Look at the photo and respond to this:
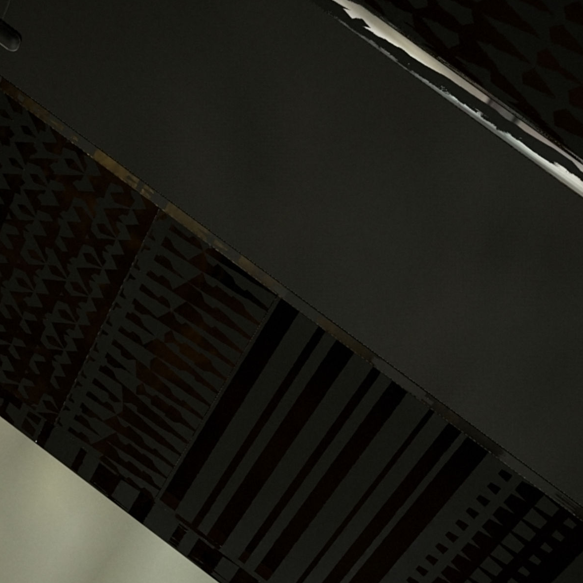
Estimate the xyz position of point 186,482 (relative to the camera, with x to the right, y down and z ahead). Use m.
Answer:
(-0.228, 0.414, 3.992)

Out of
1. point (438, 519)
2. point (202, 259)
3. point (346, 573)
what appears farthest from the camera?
point (202, 259)

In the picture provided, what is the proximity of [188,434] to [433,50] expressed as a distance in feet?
3.964

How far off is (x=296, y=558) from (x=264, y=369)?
51.4 centimetres

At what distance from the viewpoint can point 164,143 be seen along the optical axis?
337.6 cm

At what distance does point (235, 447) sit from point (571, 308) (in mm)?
941

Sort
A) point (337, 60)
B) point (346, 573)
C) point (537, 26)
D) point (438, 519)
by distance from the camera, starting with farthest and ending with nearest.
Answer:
point (346, 573) → point (438, 519) → point (337, 60) → point (537, 26)

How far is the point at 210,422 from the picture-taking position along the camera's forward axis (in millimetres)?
3830

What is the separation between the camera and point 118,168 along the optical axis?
3504 mm

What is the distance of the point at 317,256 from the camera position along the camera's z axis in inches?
131.76

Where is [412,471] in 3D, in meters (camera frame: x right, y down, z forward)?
(0.237, 0.353, 3.605)

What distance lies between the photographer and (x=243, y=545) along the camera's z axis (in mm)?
3969

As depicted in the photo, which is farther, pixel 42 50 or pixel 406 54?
pixel 42 50

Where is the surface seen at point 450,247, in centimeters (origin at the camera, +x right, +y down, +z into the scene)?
(27.5, -7.6, 317.3)

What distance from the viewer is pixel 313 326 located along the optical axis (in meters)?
3.460

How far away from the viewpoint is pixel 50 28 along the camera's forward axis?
10.996 ft

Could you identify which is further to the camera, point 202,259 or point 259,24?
point 202,259

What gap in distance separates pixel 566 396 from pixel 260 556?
0.986 meters

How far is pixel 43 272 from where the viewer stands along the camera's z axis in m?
3.772

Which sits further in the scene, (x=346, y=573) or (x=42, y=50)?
(x=346, y=573)

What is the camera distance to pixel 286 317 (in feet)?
11.577

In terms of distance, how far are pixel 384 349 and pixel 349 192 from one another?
0.342 metres

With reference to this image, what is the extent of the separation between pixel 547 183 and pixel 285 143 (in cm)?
49.6
